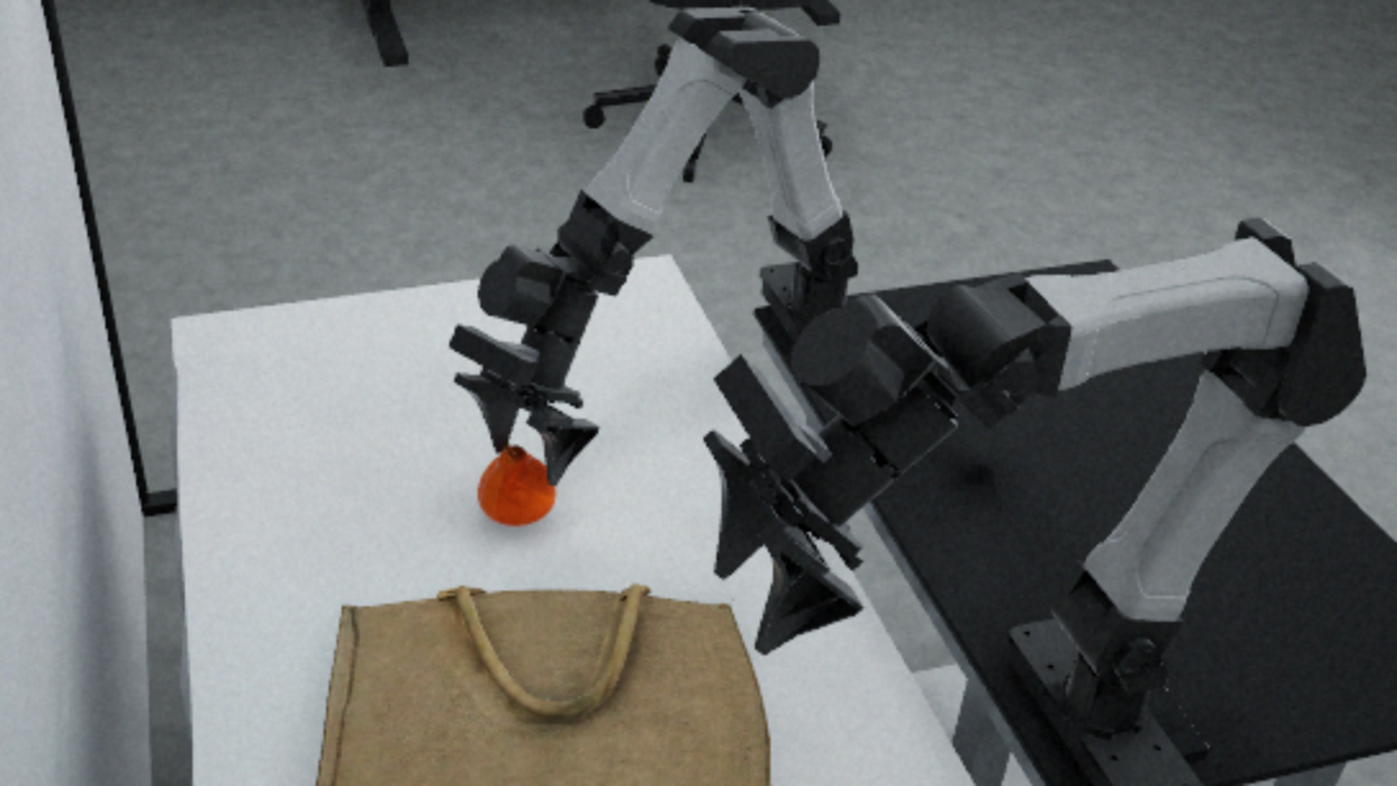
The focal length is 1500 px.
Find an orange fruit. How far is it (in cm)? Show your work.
Pixel: (514, 497)
Edge pixels: (485, 468), (548, 513)
Size in the image = sqrt((548 - 485)**2 + (513 - 468)**2) = 77 px
True size ~ 8.2 cm
Distance from the camera = focal length * true size / size in the image = 1500 * 8.2 / 77 = 159.7 cm
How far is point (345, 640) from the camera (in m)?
1.395
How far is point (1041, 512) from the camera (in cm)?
151.0
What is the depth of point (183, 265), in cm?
334.0
